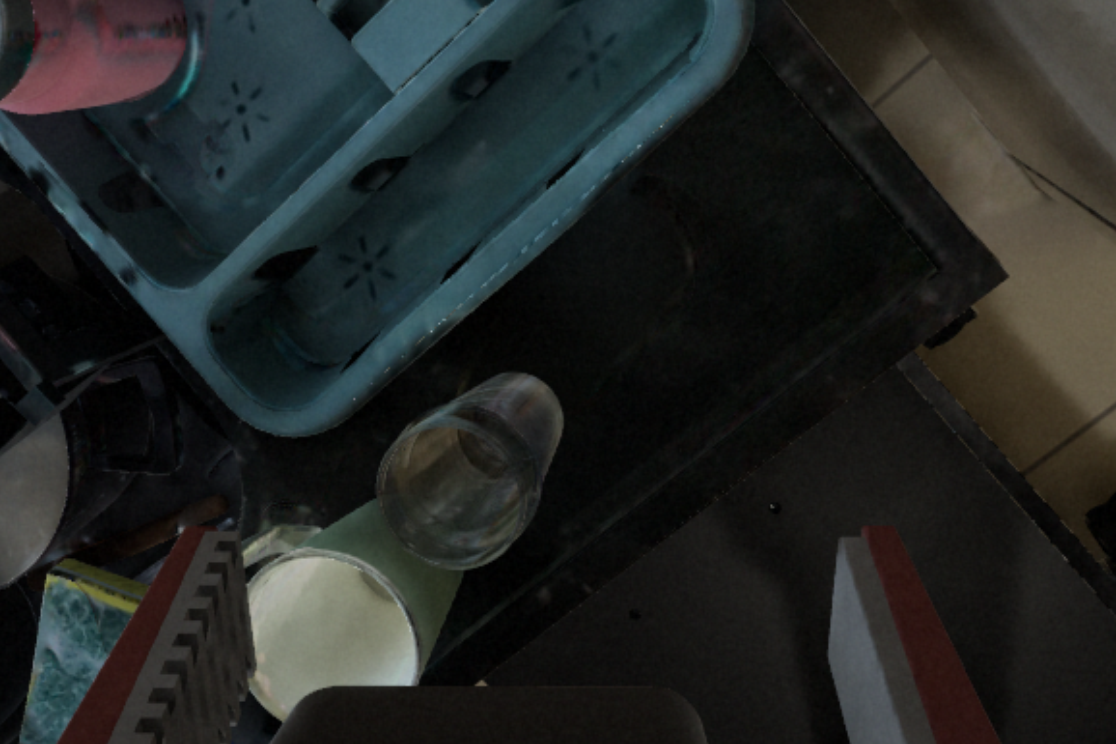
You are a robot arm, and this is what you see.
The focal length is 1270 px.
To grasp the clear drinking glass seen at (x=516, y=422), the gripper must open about 67 mm.
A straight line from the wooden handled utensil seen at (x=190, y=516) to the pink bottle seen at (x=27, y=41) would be 427 mm long.
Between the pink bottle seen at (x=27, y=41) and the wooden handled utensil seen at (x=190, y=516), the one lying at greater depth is the wooden handled utensil.
